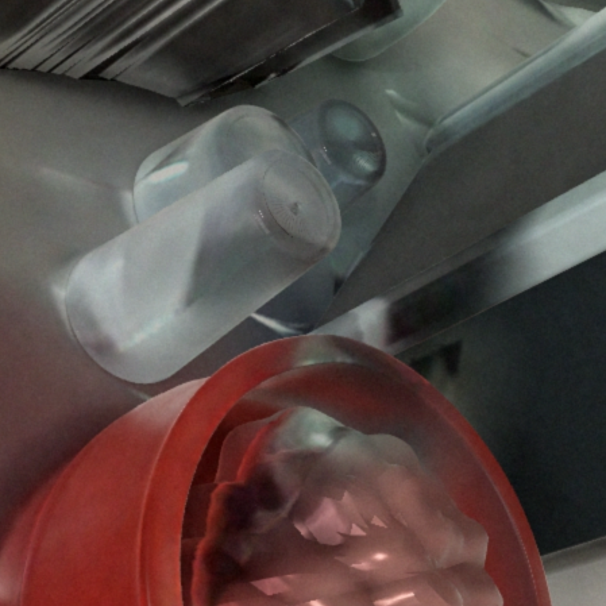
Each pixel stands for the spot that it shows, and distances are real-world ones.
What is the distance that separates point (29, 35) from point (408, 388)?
0.536 feet

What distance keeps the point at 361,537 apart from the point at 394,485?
1.8 centimetres

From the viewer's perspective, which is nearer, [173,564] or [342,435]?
[173,564]

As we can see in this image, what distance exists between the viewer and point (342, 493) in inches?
12.02

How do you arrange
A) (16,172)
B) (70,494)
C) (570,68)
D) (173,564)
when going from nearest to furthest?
1. (173,564)
2. (70,494)
3. (16,172)
4. (570,68)

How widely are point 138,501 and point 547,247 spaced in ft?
0.467

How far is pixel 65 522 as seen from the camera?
31.9cm

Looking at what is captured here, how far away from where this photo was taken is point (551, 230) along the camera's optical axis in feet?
1.141

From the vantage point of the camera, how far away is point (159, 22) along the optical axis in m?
0.400

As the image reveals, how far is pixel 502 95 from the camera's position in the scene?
525 millimetres

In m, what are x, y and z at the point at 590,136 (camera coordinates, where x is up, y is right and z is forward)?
(0.056, 0.097, 0.401)

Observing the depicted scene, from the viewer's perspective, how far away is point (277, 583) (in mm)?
291

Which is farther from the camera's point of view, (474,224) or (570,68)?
(570,68)

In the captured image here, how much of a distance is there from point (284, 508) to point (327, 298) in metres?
0.169

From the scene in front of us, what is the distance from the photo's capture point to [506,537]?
376 millimetres

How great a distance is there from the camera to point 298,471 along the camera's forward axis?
313mm

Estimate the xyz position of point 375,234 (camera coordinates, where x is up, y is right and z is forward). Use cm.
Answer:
(2.9, 3.1, 50.8)

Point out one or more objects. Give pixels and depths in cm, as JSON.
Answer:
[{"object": "small clear cup", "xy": [281, 211], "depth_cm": 33.9}]
